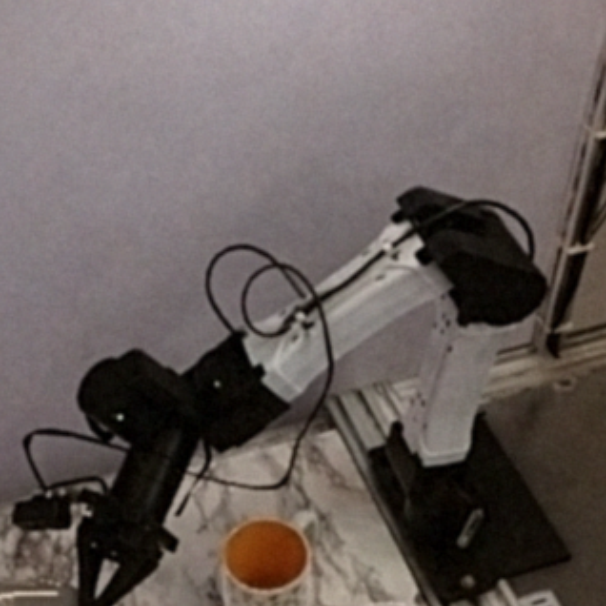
Looking through the camera, the spot at pixel column 444, row 483 is about 1080 millimeters away.
From the lens, the spot at pixel column 572, row 513 is about 1222 millimeters away.
From the camera's viewpoint, the farther of the spot at pixel column 483, row 572 and the spot at pixel column 412, row 248 is the spot at pixel column 483, row 572.
The segment joining the spot at pixel column 412, row 248 and the spot at pixel column 483, row 572 has a length of 432 millimeters.
Of the spot at pixel column 210, row 525 and the spot at pixel column 439, row 393, the camera is farther from the spot at pixel column 210, row 525.
